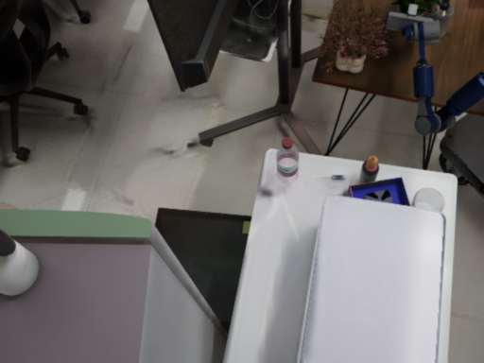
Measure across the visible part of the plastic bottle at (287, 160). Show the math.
True size ≈ 6.3 cm
Edges: (277, 160), (298, 160)
Size in the image = 298 - 277 = 21 px
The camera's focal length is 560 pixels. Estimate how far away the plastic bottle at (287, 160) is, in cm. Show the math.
Distance from the camera = focal length × true size / size in the image = 560 × 6.3 / 21 = 168.0 cm
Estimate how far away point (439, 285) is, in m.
1.382
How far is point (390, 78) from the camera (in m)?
1.944
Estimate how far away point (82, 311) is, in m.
0.938
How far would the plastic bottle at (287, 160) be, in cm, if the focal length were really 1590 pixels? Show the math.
Distance from the camera = focal length × true size / size in the image = 1590 × 6.3 / 21 = 477.0 cm
